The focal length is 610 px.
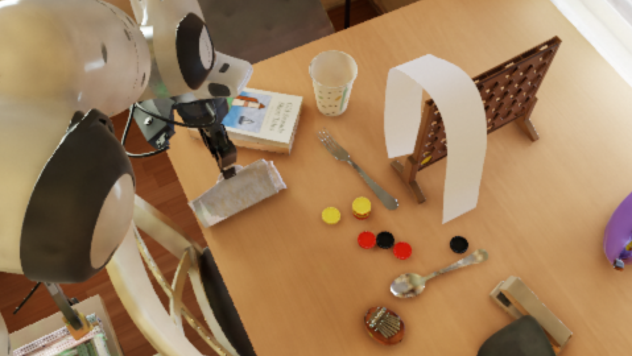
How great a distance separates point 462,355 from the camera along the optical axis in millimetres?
982

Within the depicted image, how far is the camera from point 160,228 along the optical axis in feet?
3.868

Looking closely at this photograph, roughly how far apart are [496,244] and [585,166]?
0.805ft

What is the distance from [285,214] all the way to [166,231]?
0.255 m

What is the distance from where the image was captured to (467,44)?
129.9 cm

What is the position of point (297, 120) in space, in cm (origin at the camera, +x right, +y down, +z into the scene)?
(-3.6, -11.1, 119.4)

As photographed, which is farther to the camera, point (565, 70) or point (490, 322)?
point (565, 70)

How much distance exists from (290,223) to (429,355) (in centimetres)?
32.6

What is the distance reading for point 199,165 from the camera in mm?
1161

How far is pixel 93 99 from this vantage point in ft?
1.521

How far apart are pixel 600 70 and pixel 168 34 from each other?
927 millimetres

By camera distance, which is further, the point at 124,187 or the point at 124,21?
the point at 124,21

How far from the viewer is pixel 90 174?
1.276ft

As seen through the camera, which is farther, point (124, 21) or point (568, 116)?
point (568, 116)

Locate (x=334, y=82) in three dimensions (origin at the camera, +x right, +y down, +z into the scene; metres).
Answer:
(0.037, -0.189, 1.216)

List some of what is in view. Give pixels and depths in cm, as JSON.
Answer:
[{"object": "silver utensil", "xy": [380, 194], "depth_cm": 112.1}, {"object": "brown game board", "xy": [491, 81], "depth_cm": 96.0}, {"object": "white paper", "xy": [469, 156], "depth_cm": 98.1}, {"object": "paper cup", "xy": [331, 66], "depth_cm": 118.1}, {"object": "folded white towel", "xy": [247, 179], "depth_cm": 106.4}]

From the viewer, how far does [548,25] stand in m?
1.322

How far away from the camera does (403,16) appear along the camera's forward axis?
1.340 metres
